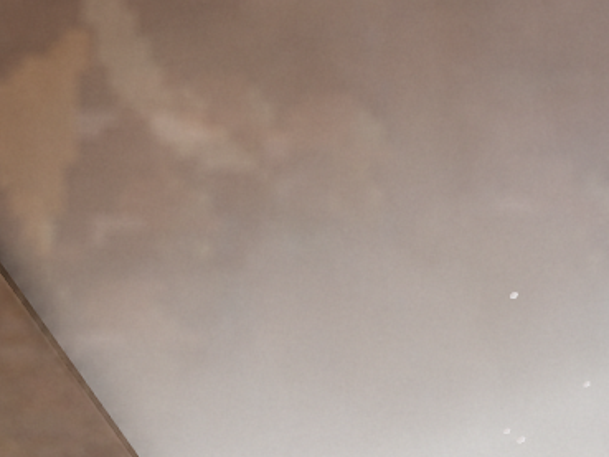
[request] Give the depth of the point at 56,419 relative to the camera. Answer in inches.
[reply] 6.7 in
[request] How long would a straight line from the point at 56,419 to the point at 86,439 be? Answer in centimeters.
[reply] 0.6 cm
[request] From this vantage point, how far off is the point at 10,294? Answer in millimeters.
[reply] 155 mm
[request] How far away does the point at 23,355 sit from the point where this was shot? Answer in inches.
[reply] 6.4 in
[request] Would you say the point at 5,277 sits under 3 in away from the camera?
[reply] No
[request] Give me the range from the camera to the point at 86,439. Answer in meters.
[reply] 0.172 m
